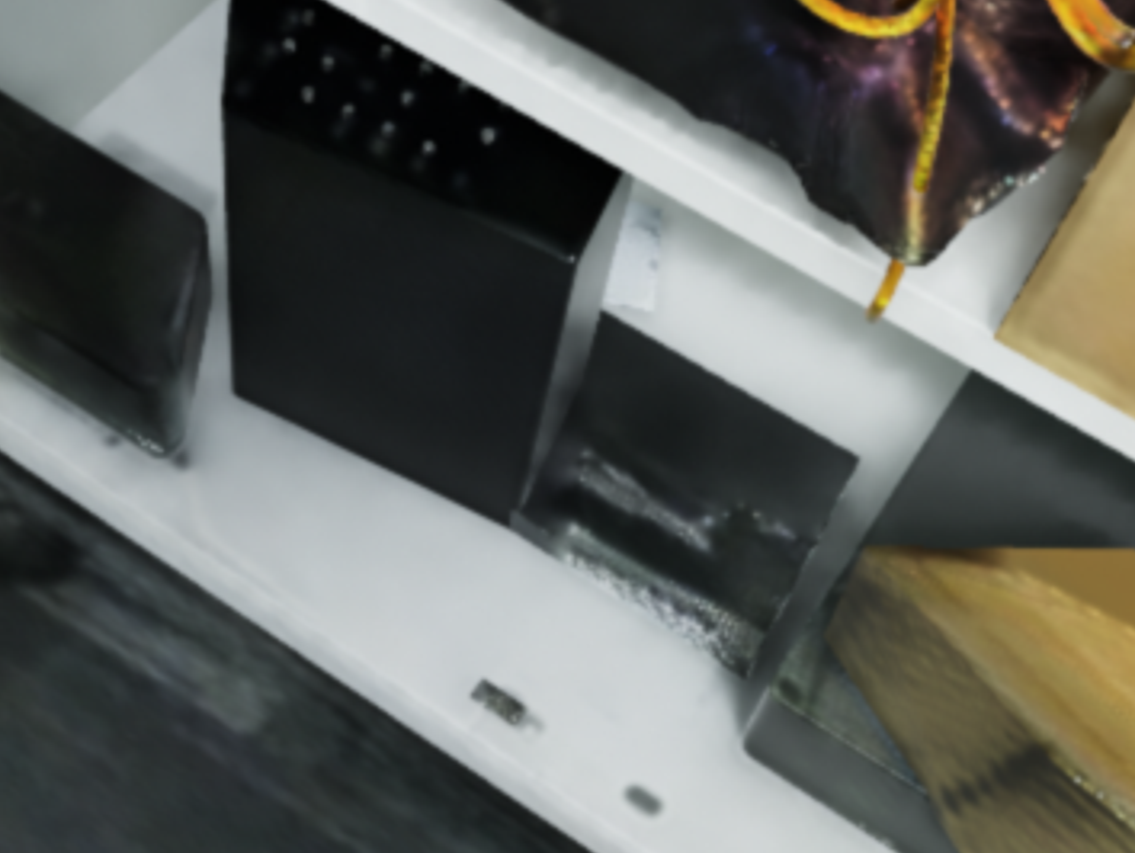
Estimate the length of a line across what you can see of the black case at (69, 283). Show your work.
True size ≈ 12.2 cm
Endpoints: (18, 368), (137, 173)
Size in pixels = √((137 − 18)² + (368 − 173)²) = 228 px
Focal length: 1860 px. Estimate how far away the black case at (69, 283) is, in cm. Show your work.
Depth = focal length × true size / size in pixels = 1860 × 12.2 / 228 = 99.5 cm
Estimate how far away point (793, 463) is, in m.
0.999
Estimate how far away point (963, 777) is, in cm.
78.3
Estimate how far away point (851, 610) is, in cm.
81.7
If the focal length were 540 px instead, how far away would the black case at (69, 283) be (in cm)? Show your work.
Depth = focal length × true size / size in pixels = 540 × 12.2 / 228 = 28.9 cm
